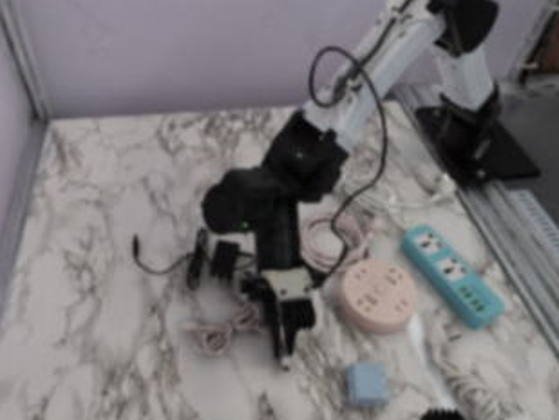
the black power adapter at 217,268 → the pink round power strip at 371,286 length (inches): 8
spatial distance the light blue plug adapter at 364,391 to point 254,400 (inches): 5
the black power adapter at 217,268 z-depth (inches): 26
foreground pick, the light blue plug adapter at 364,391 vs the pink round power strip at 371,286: light blue plug adapter
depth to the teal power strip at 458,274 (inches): 27
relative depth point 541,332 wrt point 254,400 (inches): 4
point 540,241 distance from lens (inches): 30
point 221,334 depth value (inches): 23
